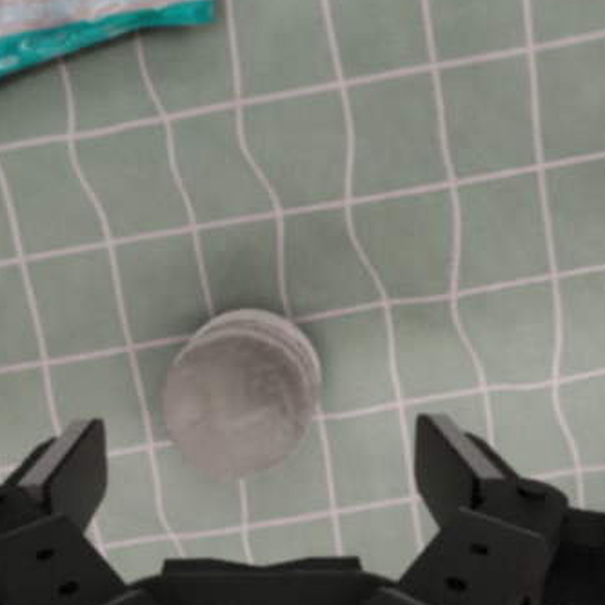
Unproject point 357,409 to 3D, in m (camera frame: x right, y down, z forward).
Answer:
(0.025, 0.051, 0.252)

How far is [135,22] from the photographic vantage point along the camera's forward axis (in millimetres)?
197

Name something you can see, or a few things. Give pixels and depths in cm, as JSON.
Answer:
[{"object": "small round jar", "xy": [249, 317], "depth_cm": 22.1}]

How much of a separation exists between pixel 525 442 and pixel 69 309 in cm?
22.4

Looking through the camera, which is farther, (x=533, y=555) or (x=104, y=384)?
(x=104, y=384)

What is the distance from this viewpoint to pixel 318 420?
25.2cm

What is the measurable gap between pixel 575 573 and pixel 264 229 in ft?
0.559

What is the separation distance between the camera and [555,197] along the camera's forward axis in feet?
0.793

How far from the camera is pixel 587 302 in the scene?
0.826ft

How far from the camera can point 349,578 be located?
0.079m

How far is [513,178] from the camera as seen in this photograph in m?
0.238

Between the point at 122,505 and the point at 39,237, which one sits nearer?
the point at 39,237

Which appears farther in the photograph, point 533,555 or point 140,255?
point 140,255

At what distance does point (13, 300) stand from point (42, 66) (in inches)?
4.08

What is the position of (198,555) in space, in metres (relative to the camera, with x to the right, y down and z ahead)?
(-0.052, 0.126, 0.259)

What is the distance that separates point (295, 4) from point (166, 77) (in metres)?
0.062

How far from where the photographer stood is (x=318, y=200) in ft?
0.763

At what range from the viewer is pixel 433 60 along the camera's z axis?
0.742ft
